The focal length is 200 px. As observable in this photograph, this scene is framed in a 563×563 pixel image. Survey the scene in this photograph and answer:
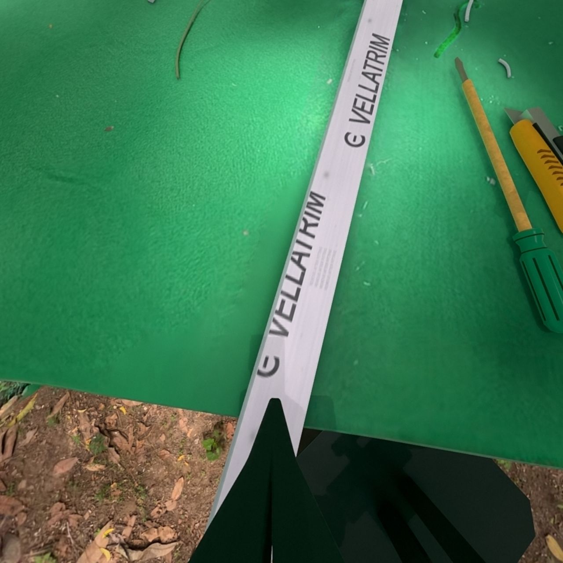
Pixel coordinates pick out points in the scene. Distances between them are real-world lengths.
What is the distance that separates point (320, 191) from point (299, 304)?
0.302 feet

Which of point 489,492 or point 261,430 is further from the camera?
point 489,492

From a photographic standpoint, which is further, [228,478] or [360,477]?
[360,477]

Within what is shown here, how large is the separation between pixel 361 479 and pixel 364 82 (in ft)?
2.983

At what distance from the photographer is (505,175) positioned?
19.0 centimetres

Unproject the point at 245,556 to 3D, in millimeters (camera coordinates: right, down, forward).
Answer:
(-7, 57, 42)

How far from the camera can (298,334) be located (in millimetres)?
136

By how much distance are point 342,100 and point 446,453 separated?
3.123ft

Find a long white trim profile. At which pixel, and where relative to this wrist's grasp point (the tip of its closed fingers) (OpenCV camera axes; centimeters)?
(299,287), offset (1.6, -5.7, 4.3)

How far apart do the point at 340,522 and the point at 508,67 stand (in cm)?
101.8

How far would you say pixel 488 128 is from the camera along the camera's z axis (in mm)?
201

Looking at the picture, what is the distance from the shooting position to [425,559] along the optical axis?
1.475 feet

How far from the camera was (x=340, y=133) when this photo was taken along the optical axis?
174mm

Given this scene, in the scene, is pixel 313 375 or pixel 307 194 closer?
pixel 313 375

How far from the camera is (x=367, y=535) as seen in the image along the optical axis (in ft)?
1.917

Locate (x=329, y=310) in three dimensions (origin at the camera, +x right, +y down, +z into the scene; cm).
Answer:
(3.4, 2.0, 14.2)

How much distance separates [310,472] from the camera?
617 mm

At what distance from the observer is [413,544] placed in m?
0.485
